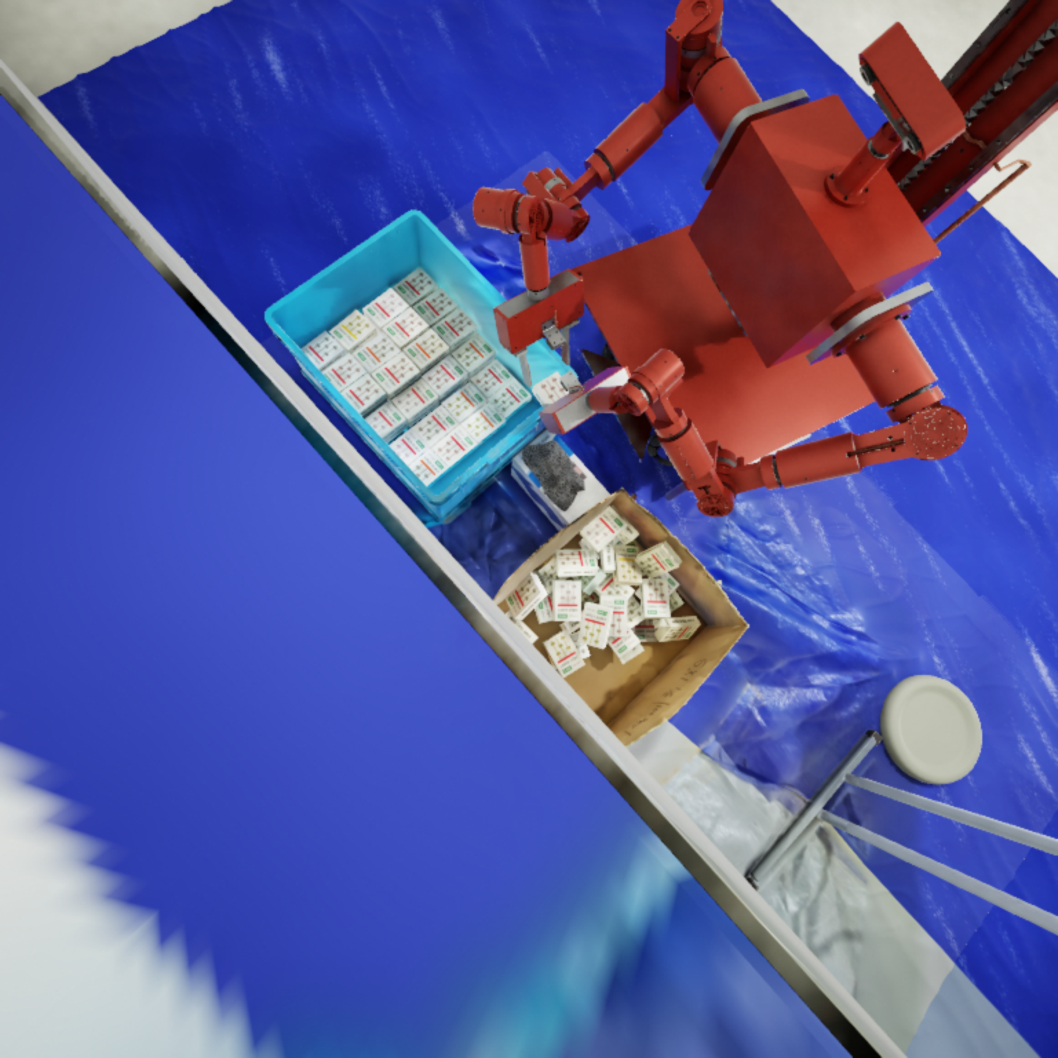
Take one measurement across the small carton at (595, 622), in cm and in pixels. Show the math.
True size ≈ 9.6 cm
Opposite edges: (591, 646), (599, 604)
Size in pixels = √((599 − 591)² + (646 − 604)²) = 43 px
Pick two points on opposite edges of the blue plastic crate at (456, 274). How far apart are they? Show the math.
True size ≈ 44.7 cm
Opposite edges: (348, 422), (494, 289)
Size in pixels = √((494 − 348)² + (422 − 289)²) = 197 px
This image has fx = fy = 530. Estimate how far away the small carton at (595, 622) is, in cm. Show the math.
Depth = focal length × true size / size in pixels = 530 × 9.6 / 43 = 118.3 cm
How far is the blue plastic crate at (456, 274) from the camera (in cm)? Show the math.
Depth = focal length × true size / size in pixels = 530 × 44.7 / 197 = 120.3 cm
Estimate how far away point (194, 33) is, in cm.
150.1
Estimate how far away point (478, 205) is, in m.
0.811
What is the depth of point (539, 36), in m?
1.651
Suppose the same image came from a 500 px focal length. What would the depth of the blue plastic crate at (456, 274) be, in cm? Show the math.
Depth = focal length × true size / size in pixels = 500 × 44.7 / 197 = 113.5 cm
